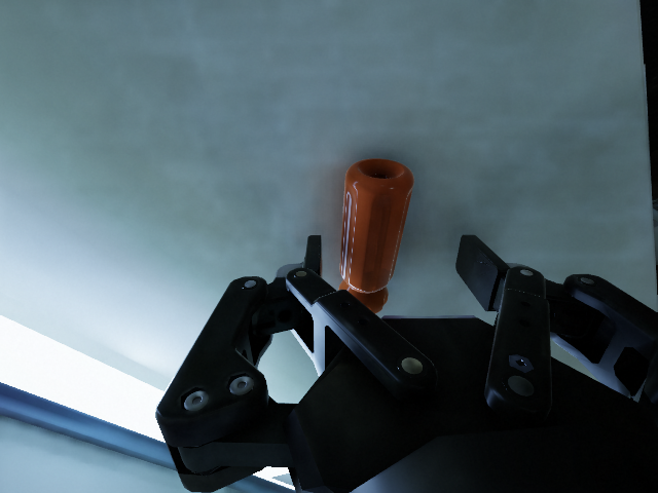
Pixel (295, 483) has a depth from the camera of 6.9 cm.
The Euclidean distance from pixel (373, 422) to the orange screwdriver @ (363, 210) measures 8.4 cm.
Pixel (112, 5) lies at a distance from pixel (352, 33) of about 8.7 cm.
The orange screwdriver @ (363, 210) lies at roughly 13.0 cm from the camera.
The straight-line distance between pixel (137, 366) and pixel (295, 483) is 25.1 cm.
